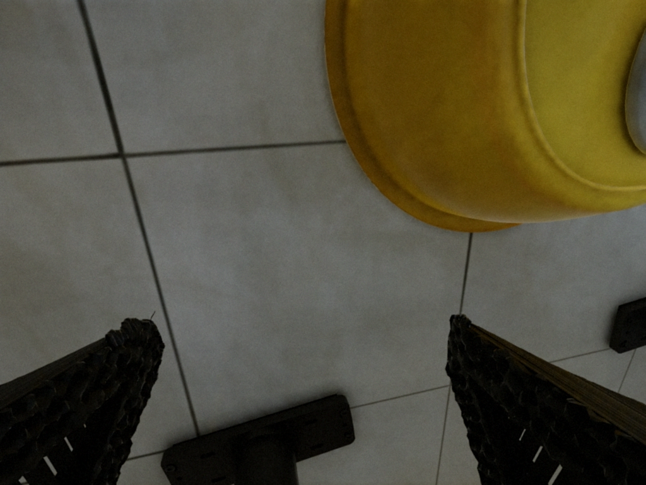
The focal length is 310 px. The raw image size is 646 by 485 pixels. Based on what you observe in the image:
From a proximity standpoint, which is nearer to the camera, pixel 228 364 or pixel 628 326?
pixel 228 364

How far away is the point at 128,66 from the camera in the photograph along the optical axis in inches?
8.28

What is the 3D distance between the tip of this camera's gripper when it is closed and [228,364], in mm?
245

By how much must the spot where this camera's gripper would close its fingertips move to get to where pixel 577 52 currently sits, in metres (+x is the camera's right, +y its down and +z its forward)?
(0.133, -0.124, 0.057)

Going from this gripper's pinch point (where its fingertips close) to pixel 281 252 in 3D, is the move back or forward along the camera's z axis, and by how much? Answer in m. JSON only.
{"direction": "forward", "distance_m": 0.181}

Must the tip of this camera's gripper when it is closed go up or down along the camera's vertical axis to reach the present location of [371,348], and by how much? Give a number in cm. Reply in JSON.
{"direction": "down", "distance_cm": 8.6}

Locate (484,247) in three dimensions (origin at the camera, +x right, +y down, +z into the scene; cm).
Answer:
(16.9, 0.5, 32.9)

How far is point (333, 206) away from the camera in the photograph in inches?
10.90

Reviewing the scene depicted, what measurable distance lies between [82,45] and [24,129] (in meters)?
0.069

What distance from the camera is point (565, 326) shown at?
1.321ft

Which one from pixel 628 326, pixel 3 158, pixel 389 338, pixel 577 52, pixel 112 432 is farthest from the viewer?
pixel 628 326

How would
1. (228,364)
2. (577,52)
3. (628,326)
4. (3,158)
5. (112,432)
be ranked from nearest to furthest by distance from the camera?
(112,432), (577,52), (3,158), (228,364), (628,326)

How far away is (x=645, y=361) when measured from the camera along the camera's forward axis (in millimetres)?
471

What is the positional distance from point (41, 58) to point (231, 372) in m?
0.286

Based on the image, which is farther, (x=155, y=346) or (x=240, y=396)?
(x=240, y=396)

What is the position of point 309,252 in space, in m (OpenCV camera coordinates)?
(-0.012, 0.009, 0.287)

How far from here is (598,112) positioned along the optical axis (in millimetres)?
171

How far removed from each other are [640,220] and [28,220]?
59.9cm

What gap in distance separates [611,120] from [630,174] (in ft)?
0.131

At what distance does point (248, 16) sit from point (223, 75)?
0.136 ft

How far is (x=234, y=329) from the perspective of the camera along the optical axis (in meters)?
0.298

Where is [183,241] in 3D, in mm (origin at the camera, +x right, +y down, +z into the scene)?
(-115, -1, 259)

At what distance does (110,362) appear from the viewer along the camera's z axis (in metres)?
0.076

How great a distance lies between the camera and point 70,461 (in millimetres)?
68

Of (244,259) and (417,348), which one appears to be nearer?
(244,259)

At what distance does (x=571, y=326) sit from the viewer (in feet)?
1.327

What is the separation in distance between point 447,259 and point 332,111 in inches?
7.36
